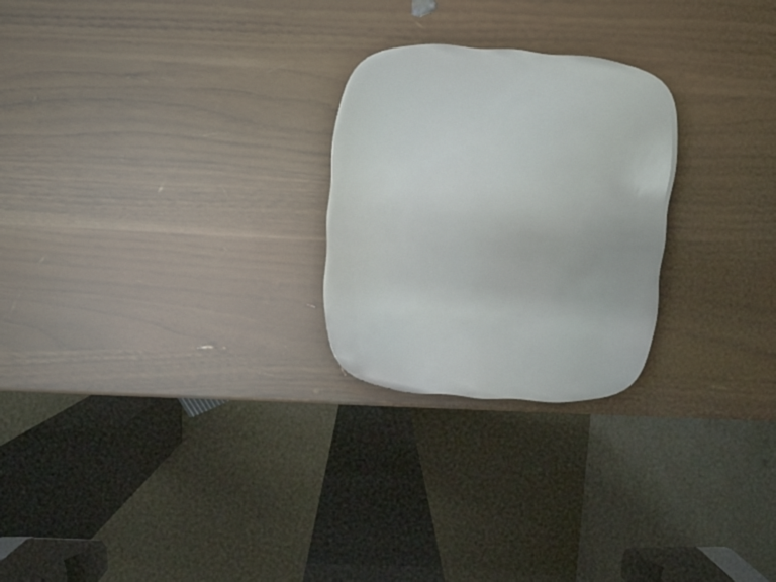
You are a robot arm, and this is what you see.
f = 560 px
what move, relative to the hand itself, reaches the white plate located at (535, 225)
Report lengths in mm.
right 105 millimeters / up 63 millimeters / forward 275 millimeters
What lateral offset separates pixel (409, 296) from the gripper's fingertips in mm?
right 24 millimeters
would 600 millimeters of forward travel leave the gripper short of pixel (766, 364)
no
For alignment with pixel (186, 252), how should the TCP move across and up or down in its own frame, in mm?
left 120 millimeters / up 46 millimeters
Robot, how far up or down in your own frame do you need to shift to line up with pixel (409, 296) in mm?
up 18 millimeters
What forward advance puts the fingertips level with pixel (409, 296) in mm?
274 millimeters
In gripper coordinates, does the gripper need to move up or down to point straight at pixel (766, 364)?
down
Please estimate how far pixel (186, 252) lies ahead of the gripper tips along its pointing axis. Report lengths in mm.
281 millimeters
